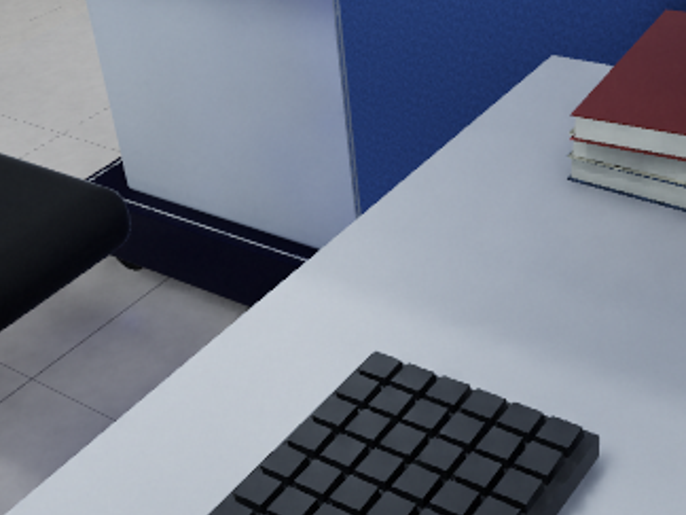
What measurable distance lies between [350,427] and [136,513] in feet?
0.333

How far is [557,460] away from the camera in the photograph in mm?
479

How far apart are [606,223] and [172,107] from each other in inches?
45.84

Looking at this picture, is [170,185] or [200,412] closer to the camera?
[200,412]

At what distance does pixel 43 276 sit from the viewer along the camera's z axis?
3.917 feet

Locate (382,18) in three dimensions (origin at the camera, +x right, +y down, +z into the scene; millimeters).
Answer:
(32, -193, 928)

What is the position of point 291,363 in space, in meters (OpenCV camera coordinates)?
(-0.026, 0.053, 0.580)

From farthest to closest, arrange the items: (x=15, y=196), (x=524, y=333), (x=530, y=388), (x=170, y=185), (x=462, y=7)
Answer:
1. (x=170, y=185)
2. (x=15, y=196)
3. (x=462, y=7)
4. (x=524, y=333)
5. (x=530, y=388)

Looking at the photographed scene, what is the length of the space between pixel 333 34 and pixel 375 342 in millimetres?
935

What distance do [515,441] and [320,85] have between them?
3.547 ft

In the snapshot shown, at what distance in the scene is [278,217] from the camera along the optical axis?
1713 millimetres

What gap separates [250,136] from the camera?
165.7 centimetres

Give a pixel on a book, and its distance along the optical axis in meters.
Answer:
[634,185], 0.673 meters

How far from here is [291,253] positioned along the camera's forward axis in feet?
5.600

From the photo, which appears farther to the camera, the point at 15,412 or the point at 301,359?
the point at 15,412

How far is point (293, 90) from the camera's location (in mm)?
1557

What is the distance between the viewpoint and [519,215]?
2.213 feet

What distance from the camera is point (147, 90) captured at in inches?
68.68
